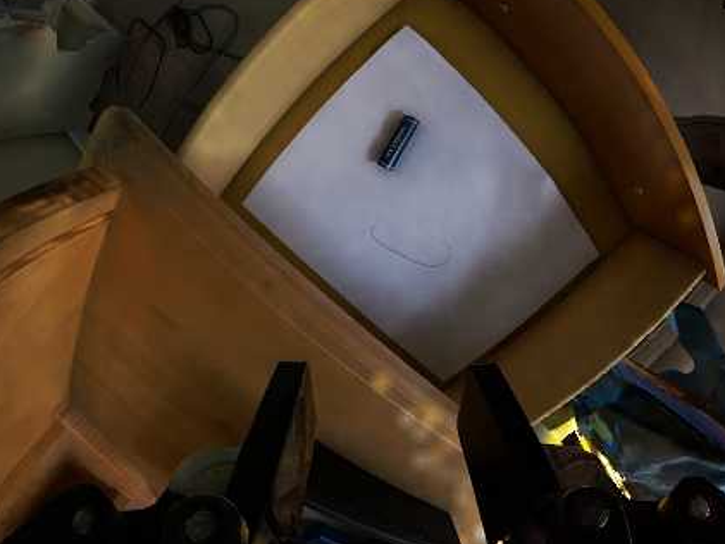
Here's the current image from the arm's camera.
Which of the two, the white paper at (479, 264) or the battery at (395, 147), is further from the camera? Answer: The white paper.
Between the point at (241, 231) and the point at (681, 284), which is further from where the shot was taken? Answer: The point at (681, 284).
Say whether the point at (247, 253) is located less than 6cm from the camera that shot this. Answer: No.
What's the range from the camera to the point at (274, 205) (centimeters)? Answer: 28.7cm.
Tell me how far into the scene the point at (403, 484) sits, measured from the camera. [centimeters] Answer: 19.2cm.
